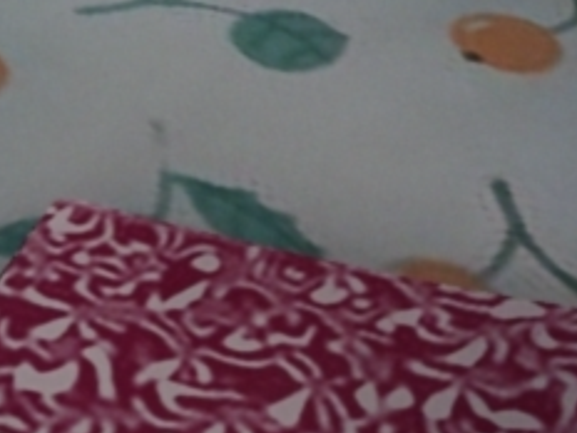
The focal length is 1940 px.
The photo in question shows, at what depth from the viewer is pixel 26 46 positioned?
0.349 metres

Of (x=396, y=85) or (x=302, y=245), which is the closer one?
(x=302, y=245)

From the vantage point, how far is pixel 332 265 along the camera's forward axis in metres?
0.293

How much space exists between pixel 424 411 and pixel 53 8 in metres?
0.131

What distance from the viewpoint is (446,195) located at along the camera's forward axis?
0.325 metres

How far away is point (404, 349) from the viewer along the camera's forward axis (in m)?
0.278

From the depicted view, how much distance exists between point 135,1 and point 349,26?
0.134 feet

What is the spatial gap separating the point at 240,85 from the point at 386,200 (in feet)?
0.134

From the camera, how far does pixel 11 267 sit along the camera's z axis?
28.2 centimetres

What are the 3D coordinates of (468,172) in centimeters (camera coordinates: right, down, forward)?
(3.1, -0.7, 33.2)

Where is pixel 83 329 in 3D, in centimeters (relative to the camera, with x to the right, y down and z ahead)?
(-2.9, 1.6, 27.3)

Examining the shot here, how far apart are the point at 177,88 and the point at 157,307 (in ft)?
0.239

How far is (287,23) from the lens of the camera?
0.367 metres

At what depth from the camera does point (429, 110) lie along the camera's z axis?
13.66 inches

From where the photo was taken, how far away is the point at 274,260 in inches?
11.54

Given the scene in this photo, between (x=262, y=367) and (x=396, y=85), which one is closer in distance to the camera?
(x=262, y=367)
